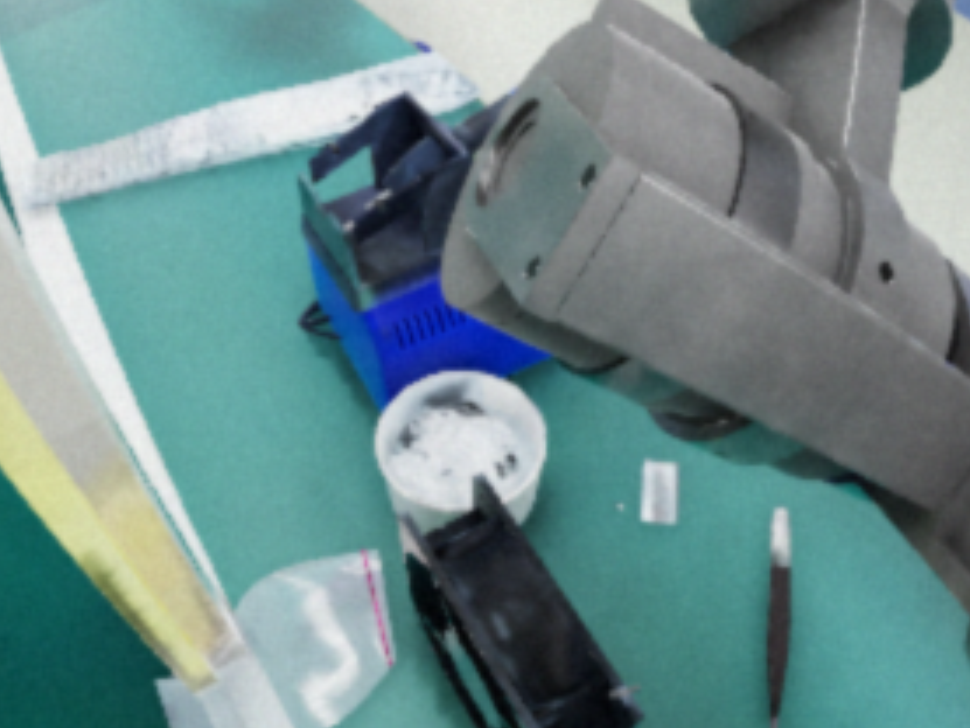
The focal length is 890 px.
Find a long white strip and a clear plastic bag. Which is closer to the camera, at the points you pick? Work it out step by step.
Long white strip: pixel (96, 173), depth: about 69.9 cm
Clear plastic bag: pixel (320, 617), depth: about 43.8 cm
Depths: 43.8 < 69.9
Closer to the camera: clear plastic bag
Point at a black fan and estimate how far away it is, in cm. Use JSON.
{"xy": [576, 708], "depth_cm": 30.7}
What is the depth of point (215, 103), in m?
0.771
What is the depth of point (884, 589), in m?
0.419
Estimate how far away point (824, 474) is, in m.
0.216
